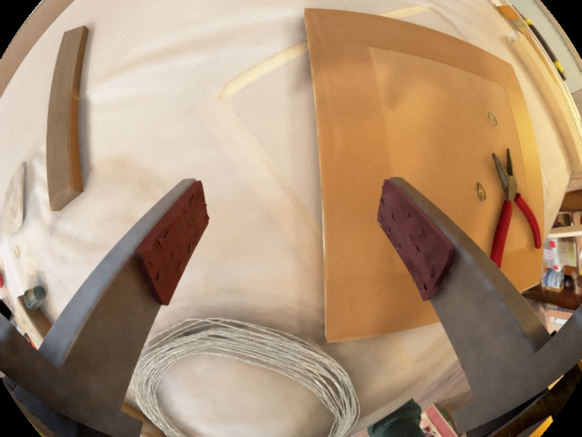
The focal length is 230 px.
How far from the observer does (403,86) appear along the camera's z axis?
0.459 feet

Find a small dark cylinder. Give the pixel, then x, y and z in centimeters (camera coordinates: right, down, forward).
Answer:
[42, 292], at (-28.9, 8.6, 14.1)

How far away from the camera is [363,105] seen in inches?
5.49

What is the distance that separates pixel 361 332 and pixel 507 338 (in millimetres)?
135

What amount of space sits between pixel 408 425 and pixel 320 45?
0.71m

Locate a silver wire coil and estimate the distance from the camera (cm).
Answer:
[226,341], 13.9 cm

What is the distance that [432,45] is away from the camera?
13.9 cm

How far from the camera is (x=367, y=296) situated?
0.462 feet

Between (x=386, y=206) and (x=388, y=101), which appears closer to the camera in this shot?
(x=386, y=206)

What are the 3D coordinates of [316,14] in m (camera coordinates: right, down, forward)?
(0.022, -0.173, 0.138)

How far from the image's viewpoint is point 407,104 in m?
0.14

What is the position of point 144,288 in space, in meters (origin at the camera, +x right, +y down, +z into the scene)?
(-0.032, 0.015, 0.040)

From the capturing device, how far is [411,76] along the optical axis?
0.459 feet

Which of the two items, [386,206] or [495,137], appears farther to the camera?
[495,137]

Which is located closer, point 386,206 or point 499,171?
point 386,206

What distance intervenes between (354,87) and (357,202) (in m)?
0.08

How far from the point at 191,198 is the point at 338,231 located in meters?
0.10

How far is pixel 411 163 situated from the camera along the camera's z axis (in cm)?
14.1

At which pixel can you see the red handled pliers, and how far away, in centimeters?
(500, 229), 13.4 centimeters

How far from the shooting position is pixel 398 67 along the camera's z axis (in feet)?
0.46
